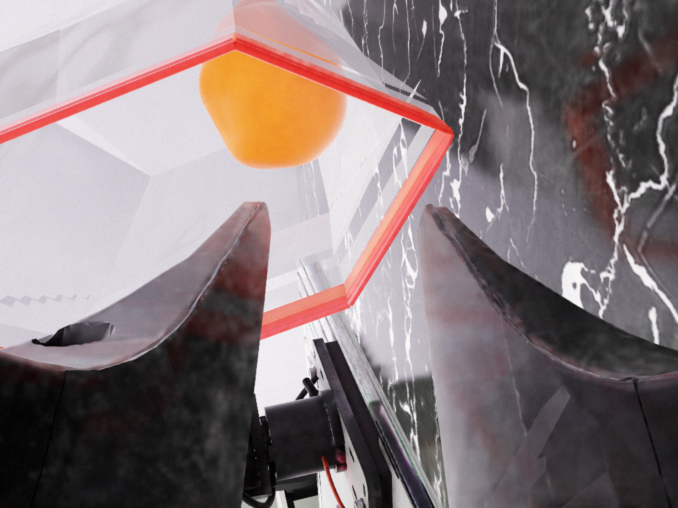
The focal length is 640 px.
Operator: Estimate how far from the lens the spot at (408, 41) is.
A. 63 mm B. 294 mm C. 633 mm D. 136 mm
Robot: B
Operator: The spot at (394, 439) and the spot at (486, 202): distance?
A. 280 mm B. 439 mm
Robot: A
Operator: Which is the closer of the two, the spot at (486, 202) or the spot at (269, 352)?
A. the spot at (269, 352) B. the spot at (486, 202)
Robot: B
